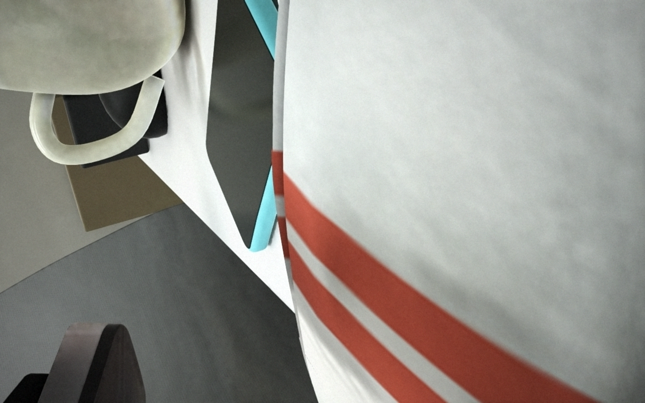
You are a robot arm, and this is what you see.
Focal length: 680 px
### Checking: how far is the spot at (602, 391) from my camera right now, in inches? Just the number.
2.6

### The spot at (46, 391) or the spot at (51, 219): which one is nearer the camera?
spot at (46, 391)

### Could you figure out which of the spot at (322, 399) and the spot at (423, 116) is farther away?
spot at (322, 399)

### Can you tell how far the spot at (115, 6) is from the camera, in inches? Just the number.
12.6

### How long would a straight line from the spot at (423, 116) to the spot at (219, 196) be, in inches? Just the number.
13.9

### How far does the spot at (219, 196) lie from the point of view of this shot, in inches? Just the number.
16.5

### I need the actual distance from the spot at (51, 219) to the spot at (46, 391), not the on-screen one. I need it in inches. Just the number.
78.7

